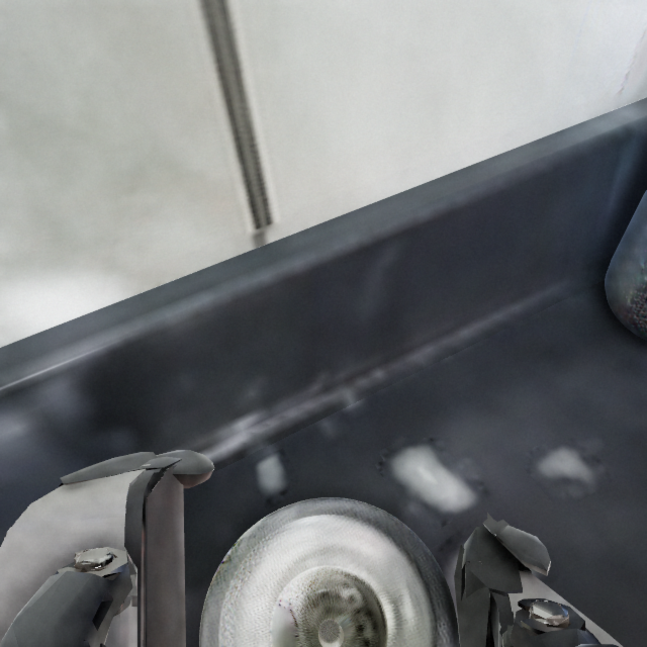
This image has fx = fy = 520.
Say the depth of the spot at <149, 501>.
A) 0.360 m
B) 0.041 m
C) 0.085 m
D) 0.175 m
C)
Is the spot at <180, 558> less than 0.21 m out from the lens?
A) Yes
B) No
A)
For my depth test, please say which of the spot at <464, 383> and the spot at <245, 619> is the farther object.
A) the spot at <245, 619>
B) the spot at <464, 383>
B)
